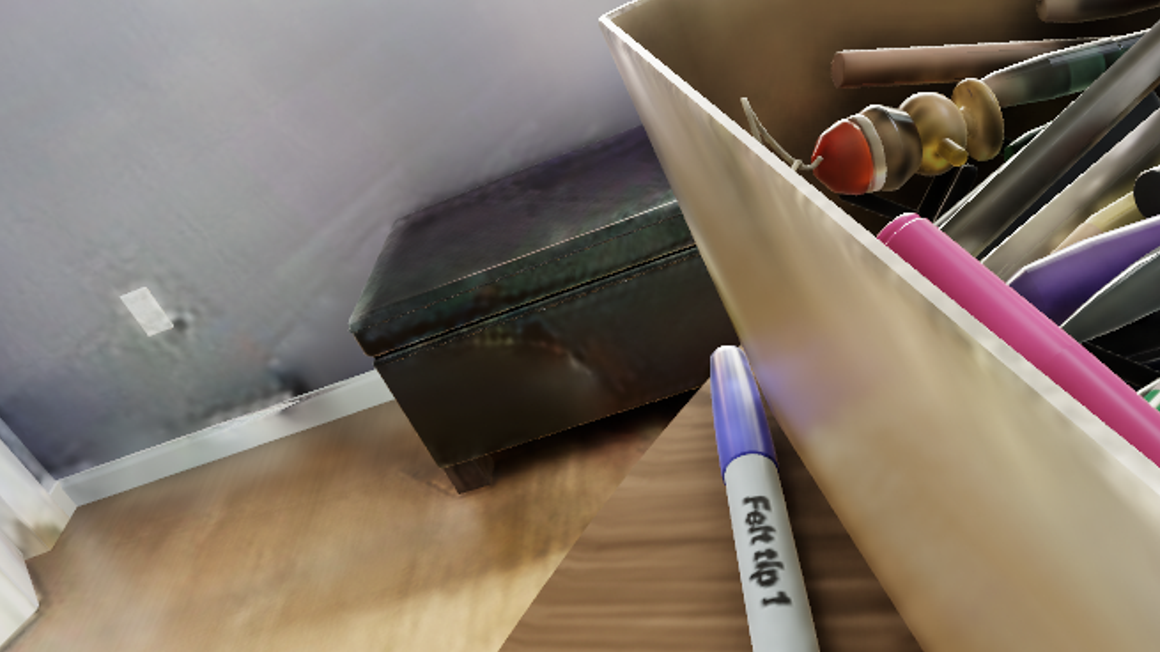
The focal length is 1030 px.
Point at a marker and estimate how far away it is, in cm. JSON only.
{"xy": [762, 525], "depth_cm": 20.4}
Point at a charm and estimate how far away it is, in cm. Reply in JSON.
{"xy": [912, 144], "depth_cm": 20.0}
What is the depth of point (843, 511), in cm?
19.5
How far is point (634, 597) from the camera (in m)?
0.22
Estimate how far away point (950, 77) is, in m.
0.21
